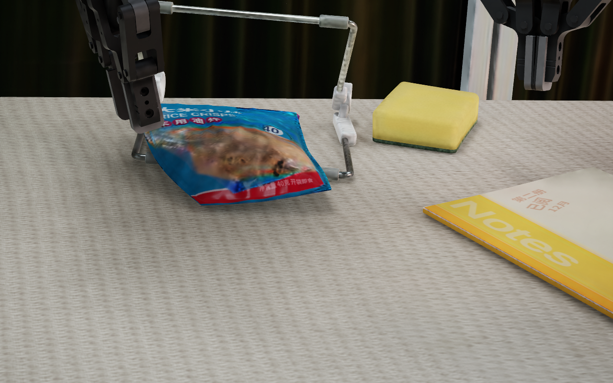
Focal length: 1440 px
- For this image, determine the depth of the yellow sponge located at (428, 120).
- about 112.8 cm
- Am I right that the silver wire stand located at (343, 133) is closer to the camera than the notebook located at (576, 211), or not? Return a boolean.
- false
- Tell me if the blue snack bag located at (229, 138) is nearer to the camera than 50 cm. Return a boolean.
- false
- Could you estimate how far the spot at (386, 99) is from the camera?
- about 117.0 cm
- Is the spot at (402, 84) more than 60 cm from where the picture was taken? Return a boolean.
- true
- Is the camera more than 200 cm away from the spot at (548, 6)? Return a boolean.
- false
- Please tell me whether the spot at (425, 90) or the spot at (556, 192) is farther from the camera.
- the spot at (425, 90)
